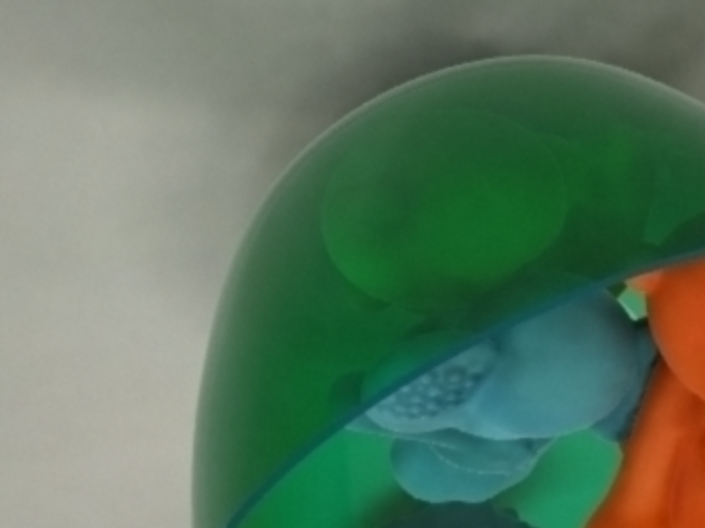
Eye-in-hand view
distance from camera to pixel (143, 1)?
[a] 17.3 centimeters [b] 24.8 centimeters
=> [a] 17.3 centimeters
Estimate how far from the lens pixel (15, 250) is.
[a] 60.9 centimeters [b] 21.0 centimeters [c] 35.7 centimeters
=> [b] 21.0 centimeters
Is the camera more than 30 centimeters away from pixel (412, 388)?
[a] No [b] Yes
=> [a] No
